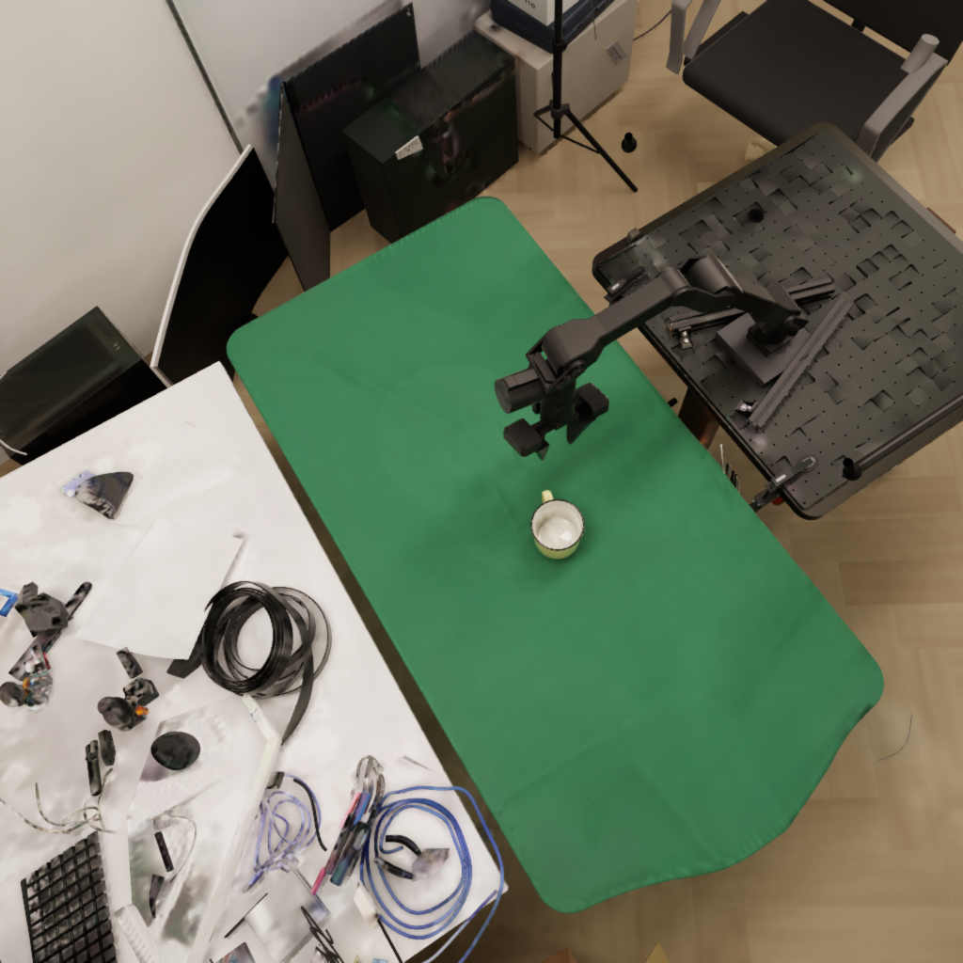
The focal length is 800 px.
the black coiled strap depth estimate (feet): 4.6
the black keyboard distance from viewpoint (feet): 4.4
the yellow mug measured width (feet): 0.3
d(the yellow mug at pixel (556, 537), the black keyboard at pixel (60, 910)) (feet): 3.5
